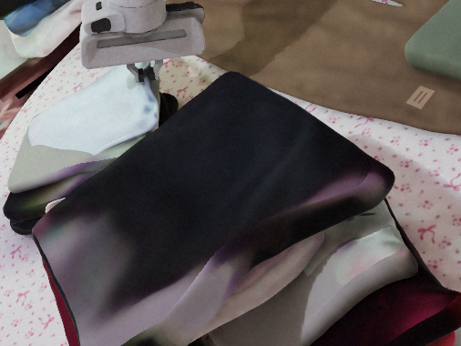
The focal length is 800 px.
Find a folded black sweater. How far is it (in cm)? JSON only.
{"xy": [117, 242], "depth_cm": 87.7}
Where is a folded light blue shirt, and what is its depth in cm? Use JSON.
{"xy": [115, 123], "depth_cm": 131.8}
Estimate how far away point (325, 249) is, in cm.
91.0
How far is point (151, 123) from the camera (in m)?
1.277
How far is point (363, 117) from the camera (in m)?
1.195
